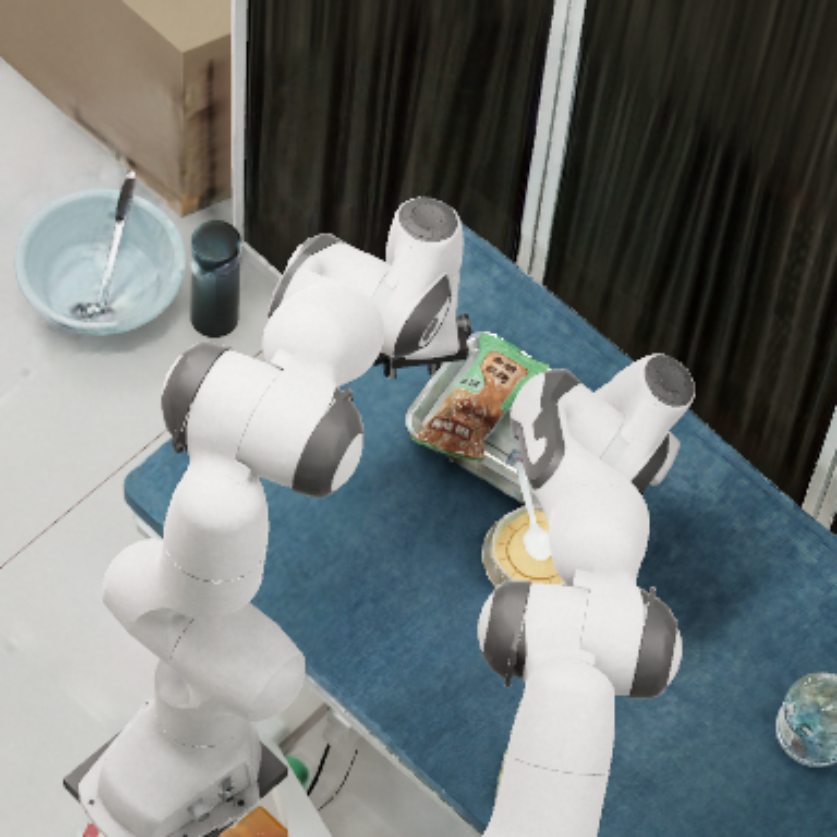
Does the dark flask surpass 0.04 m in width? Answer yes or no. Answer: yes
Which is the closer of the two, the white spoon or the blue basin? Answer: the white spoon
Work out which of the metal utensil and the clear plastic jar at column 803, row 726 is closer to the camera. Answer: the clear plastic jar
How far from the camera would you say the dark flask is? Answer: 5.32 m
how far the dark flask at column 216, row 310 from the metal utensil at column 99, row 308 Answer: 0.19 m
